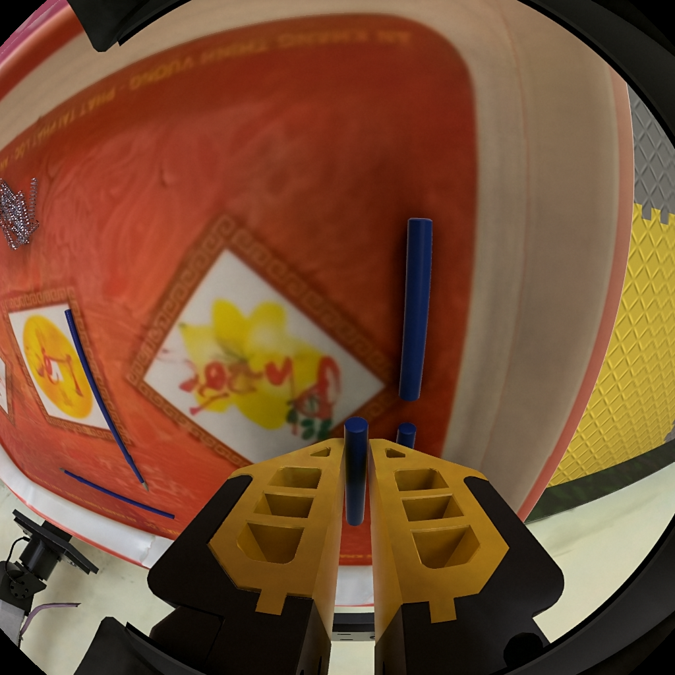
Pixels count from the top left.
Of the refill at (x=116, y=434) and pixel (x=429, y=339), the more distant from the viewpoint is the refill at (x=116, y=434).
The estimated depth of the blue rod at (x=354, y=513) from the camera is 9.9 centimeters.
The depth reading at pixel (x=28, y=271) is 8.7 centimeters.
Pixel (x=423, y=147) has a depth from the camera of 6.9 centimeters.
